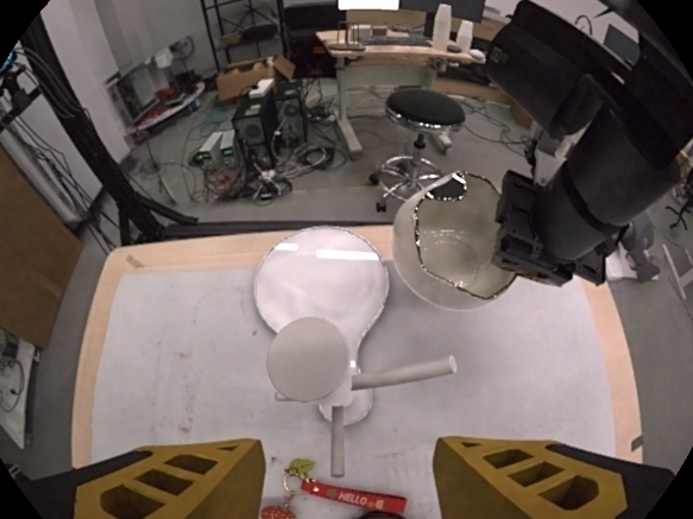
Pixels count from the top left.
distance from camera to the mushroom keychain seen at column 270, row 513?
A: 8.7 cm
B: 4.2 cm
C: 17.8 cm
C
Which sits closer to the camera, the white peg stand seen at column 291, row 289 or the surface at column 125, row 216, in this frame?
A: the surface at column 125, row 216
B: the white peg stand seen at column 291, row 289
B
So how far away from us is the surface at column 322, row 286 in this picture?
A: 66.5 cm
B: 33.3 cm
B
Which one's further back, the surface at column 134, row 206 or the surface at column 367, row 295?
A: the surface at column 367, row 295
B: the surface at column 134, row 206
B
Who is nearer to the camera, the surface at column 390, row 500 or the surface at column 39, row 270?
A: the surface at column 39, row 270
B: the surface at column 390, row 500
B
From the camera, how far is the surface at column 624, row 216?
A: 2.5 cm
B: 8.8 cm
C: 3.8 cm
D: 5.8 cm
B
